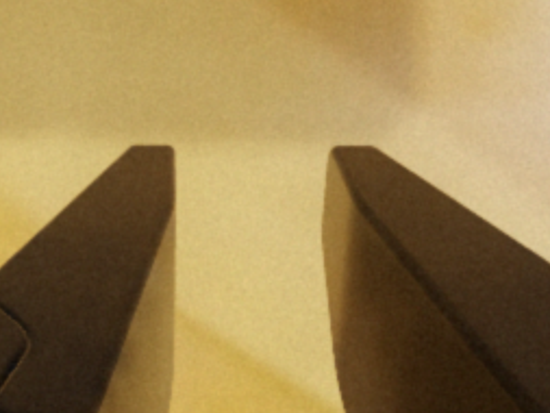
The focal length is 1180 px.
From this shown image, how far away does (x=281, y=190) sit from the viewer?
0.580 ft

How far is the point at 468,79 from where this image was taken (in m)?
0.172

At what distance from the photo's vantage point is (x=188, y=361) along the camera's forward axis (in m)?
0.187

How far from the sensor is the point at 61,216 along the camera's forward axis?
0.088 meters

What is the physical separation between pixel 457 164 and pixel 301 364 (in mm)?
40

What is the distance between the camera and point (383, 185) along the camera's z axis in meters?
0.097

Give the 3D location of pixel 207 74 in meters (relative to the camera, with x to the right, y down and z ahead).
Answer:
(-0.010, -0.019, 0.169)

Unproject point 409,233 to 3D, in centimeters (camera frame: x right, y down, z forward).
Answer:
(1.0, 0.2, 8.7)

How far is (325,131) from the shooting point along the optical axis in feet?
0.570

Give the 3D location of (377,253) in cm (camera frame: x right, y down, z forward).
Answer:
(0.8, 0.3, 8.9)

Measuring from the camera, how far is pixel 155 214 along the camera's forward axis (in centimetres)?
8.9

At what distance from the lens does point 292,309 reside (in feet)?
0.607

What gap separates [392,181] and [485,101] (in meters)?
0.079

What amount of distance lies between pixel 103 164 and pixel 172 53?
0.020 m

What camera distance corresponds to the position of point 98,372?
0.215ft

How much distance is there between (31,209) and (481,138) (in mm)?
67
